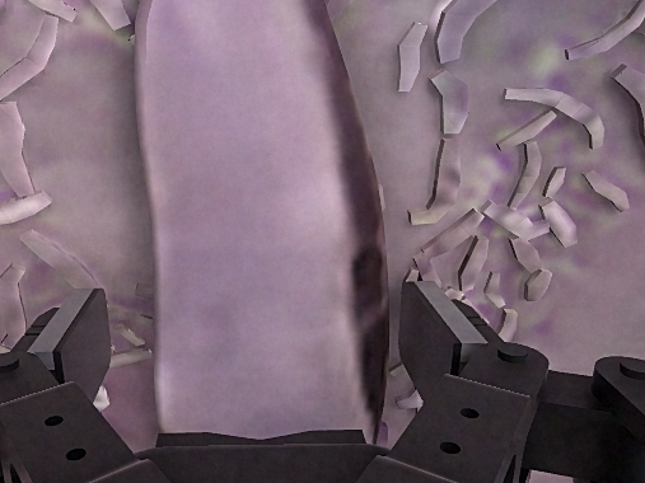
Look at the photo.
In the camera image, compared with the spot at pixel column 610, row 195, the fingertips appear lower.
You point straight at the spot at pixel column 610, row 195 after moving 9.0 cm right and 3.1 cm up.
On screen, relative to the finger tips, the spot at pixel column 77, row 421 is lower.
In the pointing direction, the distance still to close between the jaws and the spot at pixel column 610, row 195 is 0.6 cm.
